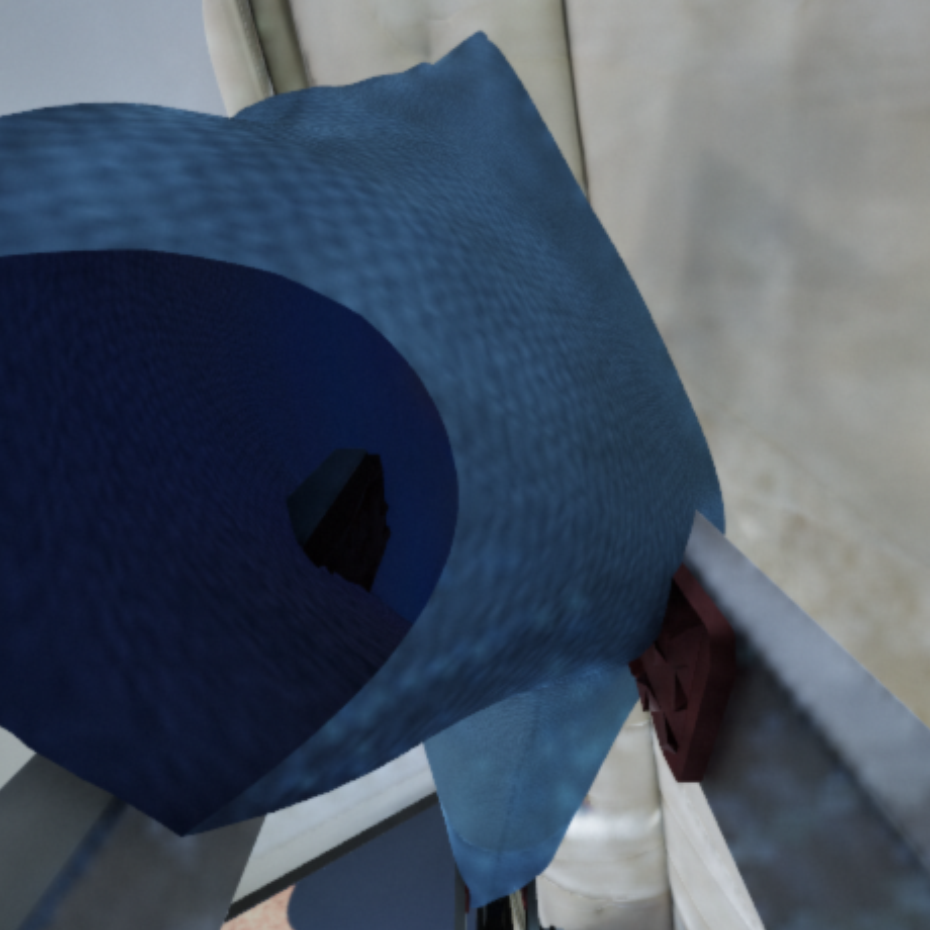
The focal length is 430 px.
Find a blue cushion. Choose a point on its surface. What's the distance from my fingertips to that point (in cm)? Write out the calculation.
Where the fingertips would meet: at (483, 501), depth: about 7.2 cm
Blue cushion: at (94, 571), depth: about 1.7 cm
Ahead = object depth - fingertip depth = 1.7 - 7.2 = -5.5 cm
Right of the fingertips: about -1.6 cm
Down from the fingertips: about -0.4 cm
Total distance = sqrt(ahead^2 + right^2 + down^2) = sqrt((-5.5)^2 + (-1.6)^2 + (-0.4)^2) = 5.7 cm
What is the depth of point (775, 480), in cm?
44.7
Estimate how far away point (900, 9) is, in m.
0.269
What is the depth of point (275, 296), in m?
0.114
